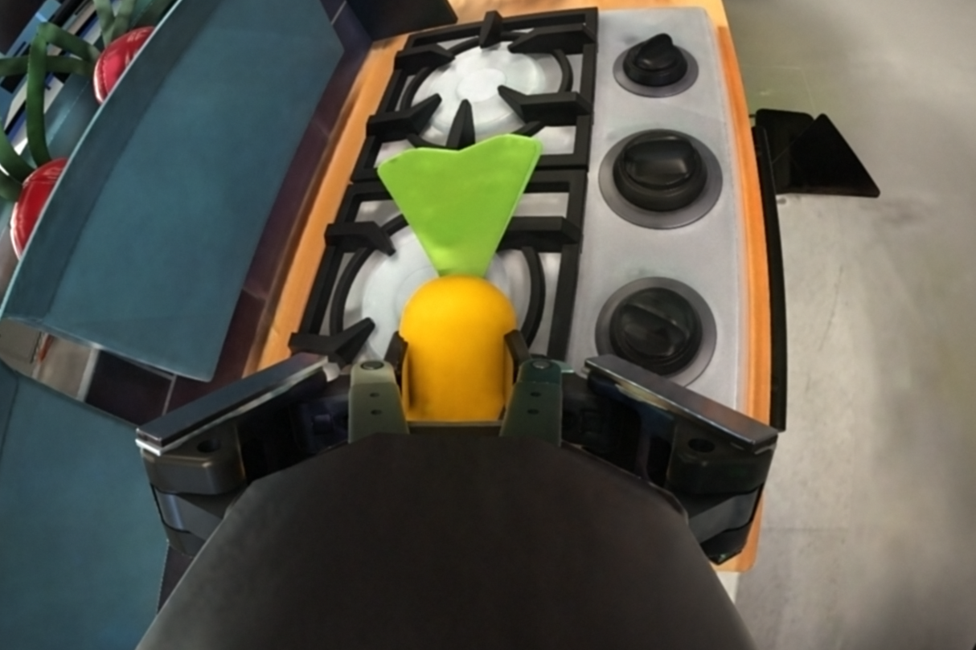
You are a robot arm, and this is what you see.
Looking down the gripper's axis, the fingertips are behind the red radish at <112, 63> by 0.025 m.
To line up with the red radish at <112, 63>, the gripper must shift left.
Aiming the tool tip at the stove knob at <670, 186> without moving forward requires 0.093 m to the right and 0.066 m up.
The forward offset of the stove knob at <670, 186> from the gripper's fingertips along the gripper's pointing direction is 0.035 m.
